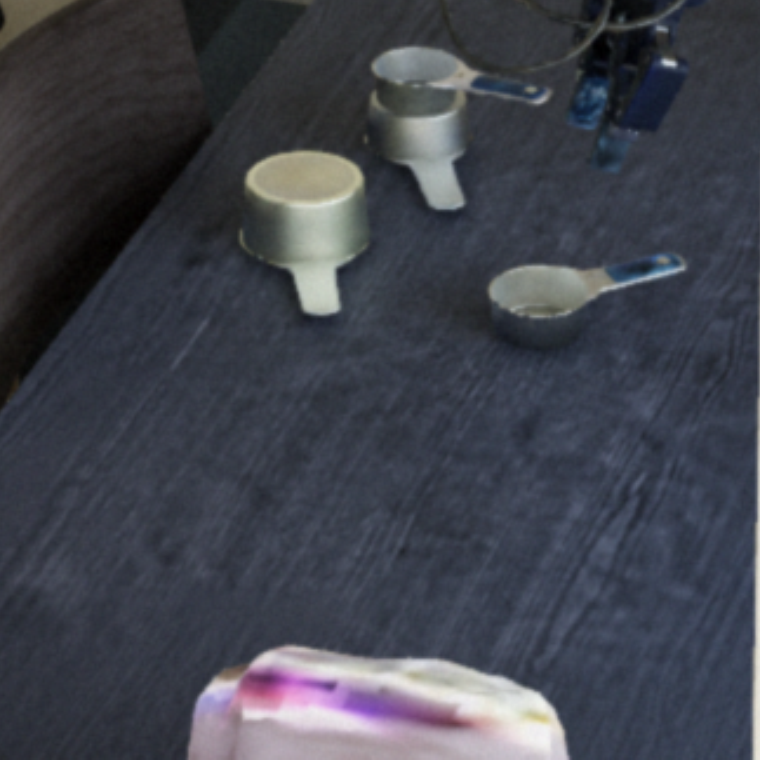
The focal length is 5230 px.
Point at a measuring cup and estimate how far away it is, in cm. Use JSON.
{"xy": [561, 295], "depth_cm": 342.7}
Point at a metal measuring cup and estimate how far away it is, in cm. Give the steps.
Pixel: (387, 140)
Endpoints: (370, 150), (465, 150)
Span in pixels = 465 - 370 = 95 px
True span ≈ 6.6 cm
Depth = focal length · true span / span in pixels = 5230 · 6.6 / 95 = 363.3 cm
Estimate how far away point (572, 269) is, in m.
3.420
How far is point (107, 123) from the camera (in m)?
3.580
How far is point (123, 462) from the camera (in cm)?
326.3
